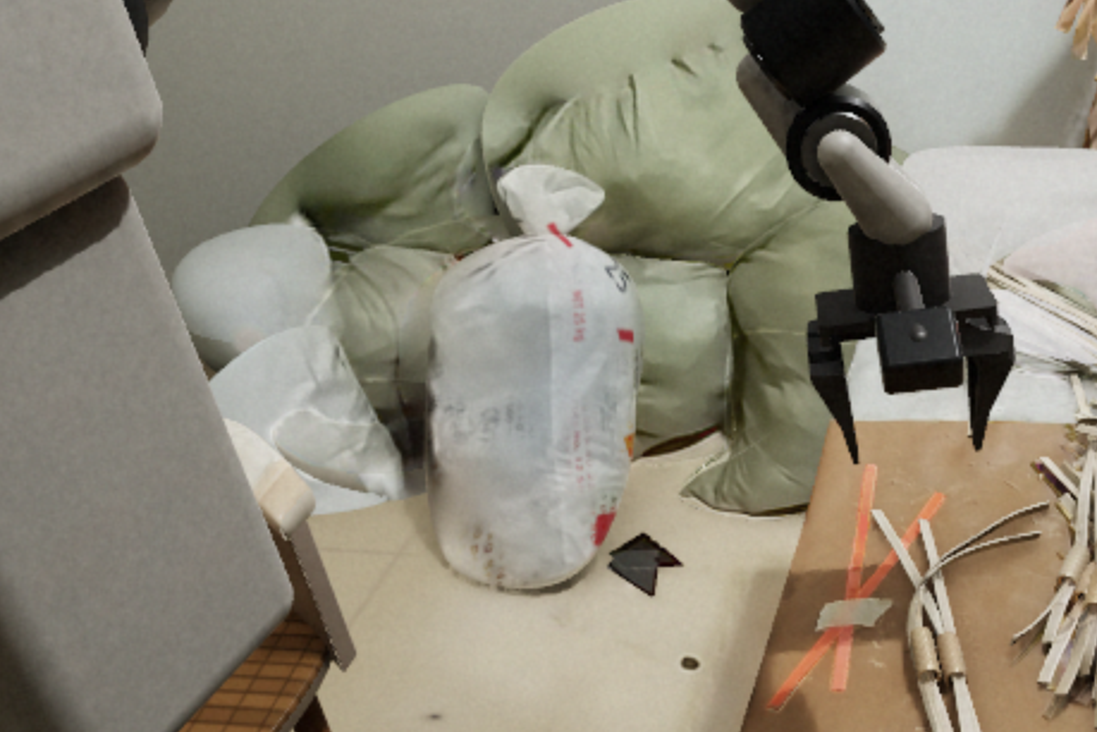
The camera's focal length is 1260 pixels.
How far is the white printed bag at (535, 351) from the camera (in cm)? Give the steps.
True span ≈ 69.2 cm
Opposite edges: (526, 588), (543, 165)
Span in pixels = √((543 − 526)² + (588 − 165)²) = 423 px
Depth = focal length × true span / span in pixels = 1260 × 69.2 / 423 = 206.1 cm
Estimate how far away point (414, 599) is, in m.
2.048
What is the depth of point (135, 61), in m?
0.557
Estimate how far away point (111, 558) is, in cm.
60.4
